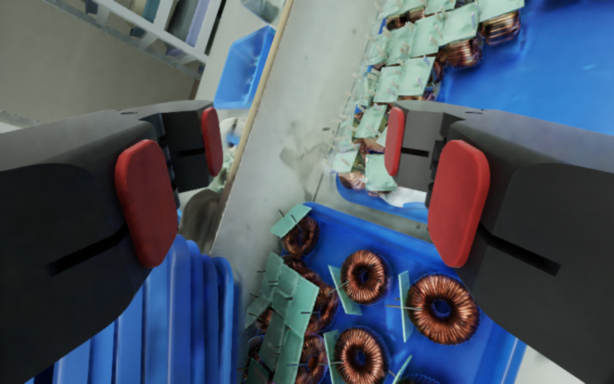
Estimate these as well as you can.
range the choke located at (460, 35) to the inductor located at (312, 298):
26.1 centimeters
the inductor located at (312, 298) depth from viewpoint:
25.6 centimeters
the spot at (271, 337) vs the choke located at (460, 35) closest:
the choke located at (460, 35)
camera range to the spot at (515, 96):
21.9 centimeters
